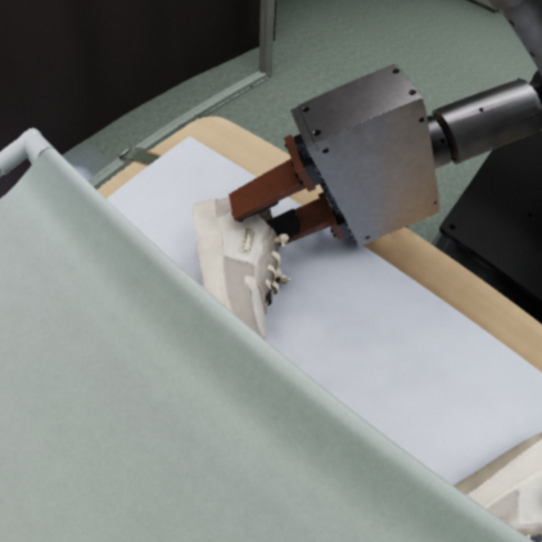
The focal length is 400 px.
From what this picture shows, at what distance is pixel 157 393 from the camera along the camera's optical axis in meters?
0.128

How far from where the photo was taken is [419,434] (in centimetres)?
29.2

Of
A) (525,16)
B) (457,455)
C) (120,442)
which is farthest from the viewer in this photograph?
(457,455)

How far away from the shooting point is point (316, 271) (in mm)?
371

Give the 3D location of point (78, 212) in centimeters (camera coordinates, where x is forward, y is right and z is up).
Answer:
(16.2, -8.5, 2.6)

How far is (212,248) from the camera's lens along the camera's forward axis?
30.6 cm

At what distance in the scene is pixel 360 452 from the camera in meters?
0.112

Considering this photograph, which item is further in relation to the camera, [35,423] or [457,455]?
[457,455]

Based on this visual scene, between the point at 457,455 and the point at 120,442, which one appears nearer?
the point at 120,442

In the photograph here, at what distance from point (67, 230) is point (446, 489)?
17.7 centimetres

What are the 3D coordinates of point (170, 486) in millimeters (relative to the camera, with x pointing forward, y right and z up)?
(113, -33, -68)

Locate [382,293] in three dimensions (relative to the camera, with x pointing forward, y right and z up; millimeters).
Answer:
(360, 102, -21)

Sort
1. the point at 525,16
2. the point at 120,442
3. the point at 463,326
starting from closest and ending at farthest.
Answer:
the point at 120,442
the point at 525,16
the point at 463,326

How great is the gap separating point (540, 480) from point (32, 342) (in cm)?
31.5

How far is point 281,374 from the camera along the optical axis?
0.125 m

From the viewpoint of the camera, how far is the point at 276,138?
1318mm

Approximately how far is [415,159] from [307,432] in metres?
0.226

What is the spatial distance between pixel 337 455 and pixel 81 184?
0.506ft

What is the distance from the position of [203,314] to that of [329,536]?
0.084 meters

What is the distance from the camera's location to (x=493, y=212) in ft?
2.180

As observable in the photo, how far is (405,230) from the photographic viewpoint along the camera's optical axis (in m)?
0.422

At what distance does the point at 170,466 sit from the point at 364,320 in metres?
0.258
